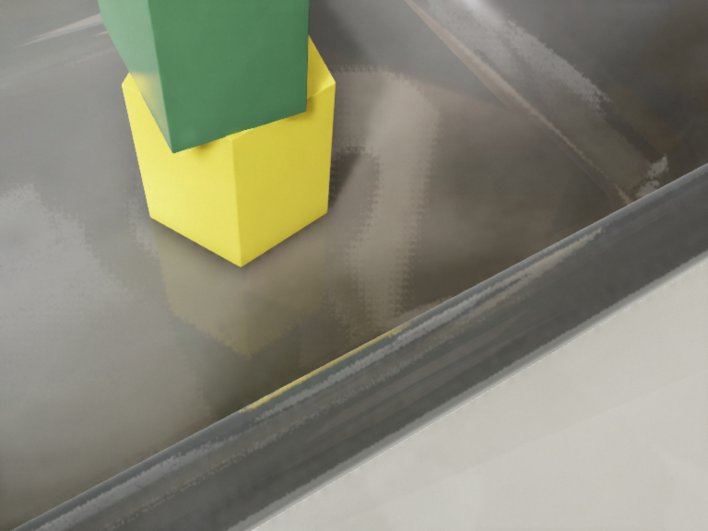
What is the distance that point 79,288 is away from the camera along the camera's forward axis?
0.171 meters

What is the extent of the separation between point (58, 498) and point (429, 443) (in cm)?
8.4

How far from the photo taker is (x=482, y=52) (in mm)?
222

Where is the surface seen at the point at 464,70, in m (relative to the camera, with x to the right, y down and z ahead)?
(0.029, -0.052, 0.219)

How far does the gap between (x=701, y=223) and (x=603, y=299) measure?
0.062ft

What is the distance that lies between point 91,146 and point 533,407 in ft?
0.450

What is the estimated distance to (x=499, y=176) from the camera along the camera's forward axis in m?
0.197

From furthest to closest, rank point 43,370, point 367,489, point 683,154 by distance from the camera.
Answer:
point 683,154 → point 43,370 → point 367,489

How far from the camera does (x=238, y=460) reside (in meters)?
0.084

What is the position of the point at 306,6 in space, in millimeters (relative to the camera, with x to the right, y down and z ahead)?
(-8, -41, 131)

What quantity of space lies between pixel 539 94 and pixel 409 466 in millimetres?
145

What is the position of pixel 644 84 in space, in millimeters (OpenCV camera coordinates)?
(69, -43, 194)

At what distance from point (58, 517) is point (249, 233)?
0.310 ft

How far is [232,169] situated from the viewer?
151 millimetres

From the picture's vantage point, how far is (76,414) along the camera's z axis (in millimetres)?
155

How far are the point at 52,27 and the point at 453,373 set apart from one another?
16.4 cm

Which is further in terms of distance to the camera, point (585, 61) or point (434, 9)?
point (434, 9)

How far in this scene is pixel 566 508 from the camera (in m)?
0.088

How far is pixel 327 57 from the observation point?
0.218 meters

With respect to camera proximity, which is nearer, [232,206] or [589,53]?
[232,206]

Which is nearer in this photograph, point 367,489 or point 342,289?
point 367,489

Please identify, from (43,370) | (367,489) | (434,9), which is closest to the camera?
(367,489)

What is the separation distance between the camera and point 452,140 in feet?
0.667
